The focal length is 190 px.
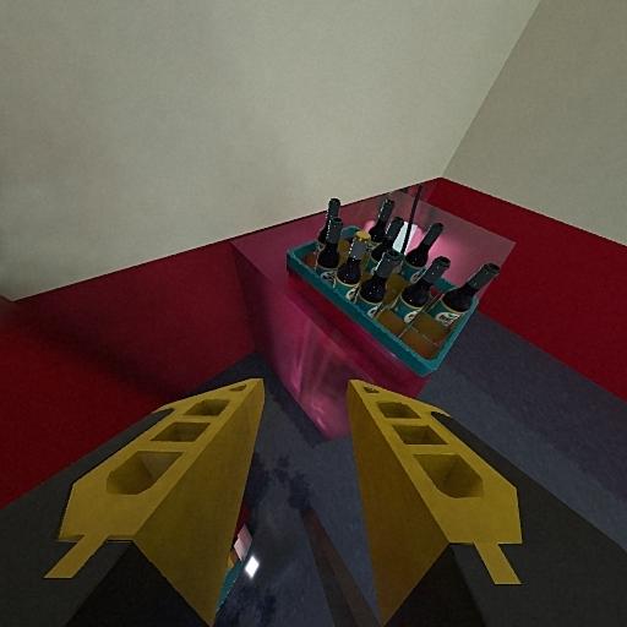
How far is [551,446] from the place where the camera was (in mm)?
1118

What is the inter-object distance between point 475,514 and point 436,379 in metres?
1.570

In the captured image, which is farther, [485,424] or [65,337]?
[485,424]

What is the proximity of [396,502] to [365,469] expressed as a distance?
0.023 meters

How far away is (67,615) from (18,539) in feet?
0.055

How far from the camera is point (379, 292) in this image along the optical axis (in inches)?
13.39

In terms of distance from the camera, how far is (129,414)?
16.81 inches

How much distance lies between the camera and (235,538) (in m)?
0.577

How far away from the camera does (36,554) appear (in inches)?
0.99

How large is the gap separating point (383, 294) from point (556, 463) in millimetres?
1711

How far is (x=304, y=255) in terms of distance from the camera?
501 millimetres

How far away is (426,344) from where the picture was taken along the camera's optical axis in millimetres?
371

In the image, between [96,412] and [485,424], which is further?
[485,424]

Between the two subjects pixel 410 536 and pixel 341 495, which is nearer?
pixel 410 536

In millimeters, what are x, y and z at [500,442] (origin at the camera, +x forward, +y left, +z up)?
(1093, -1104, -763)

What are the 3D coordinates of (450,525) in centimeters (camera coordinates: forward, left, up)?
(2.9, -2.1, -3.3)

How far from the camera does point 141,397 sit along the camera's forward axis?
1.725 ft

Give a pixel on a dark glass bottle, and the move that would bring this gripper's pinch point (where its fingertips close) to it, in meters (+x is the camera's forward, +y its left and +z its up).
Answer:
(345, 285), offset (0.291, -0.071, 0.094)
